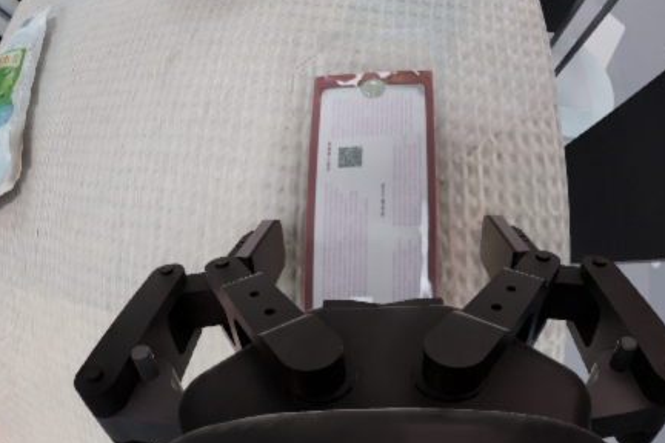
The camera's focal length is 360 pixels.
[request] Tell me the horizontal and vertical moves to align the end effector with the surface at (284, 113). Use cm. Reply in plain English.
[reply] Roughly 5.4cm left and 4.8cm up.
[request] quick check: the surface at (193, 19) left or right of the tool tip
Reply in plain English.
[reply] left
[request] Compute the lateral displacement of the surface at (354, 154) from the center of the fingertips. Use cm. Reply in plain English.
[reply] 1.2cm left or so.
[request] Along the direction of approach, how far does the surface at (354, 154) lie ahead of the tips? Use cm. Reply in plain English.
[reply] 1.3cm.
[request] Along the tool's pointing axis, how far past the tip is the surface at (284, 113)? Use cm. Reply in plain English.
[reply] Around 5.3cm forward.
[request] Moving forward 14cm along where it's aimed, does the hand stay short of the surface at (193, 19)?
[reply] Nope
